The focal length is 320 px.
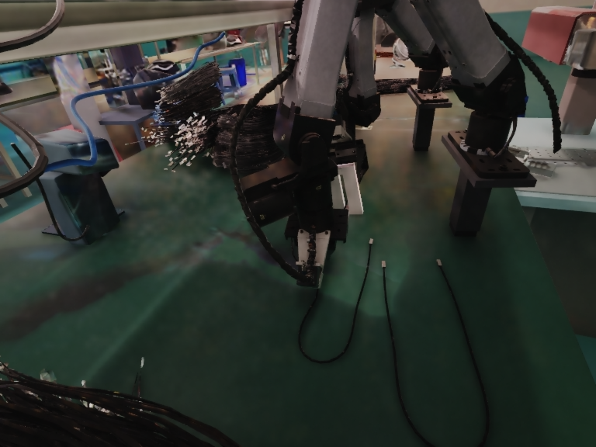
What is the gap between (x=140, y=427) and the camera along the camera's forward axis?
0.249m

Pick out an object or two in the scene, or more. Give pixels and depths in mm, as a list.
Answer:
- single black cable (485, 399): 377 mm

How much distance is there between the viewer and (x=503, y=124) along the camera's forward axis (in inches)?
19.99

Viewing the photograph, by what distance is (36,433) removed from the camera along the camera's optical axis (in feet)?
0.549

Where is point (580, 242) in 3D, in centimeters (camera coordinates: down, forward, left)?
(6.4, 109.1, -95.5)

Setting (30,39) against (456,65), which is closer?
(30,39)

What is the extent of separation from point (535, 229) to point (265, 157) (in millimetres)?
957

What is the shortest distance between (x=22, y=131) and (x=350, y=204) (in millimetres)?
650

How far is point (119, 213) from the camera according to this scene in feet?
2.661

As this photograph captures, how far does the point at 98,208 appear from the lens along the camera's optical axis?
0.722 m

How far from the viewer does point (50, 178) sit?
2.042 feet

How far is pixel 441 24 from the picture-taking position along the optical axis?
405 mm

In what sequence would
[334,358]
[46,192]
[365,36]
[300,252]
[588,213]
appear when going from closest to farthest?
[334,358] < [300,252] < [46,192] < [365,36] < [588,213]

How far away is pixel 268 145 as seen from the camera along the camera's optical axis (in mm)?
938

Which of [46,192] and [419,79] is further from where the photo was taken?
[419,79]

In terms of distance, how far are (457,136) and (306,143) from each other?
385 millimetres

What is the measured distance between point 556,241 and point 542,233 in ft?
0.184

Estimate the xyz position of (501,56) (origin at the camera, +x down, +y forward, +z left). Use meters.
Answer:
(-0.228, 0.441, -0.278)
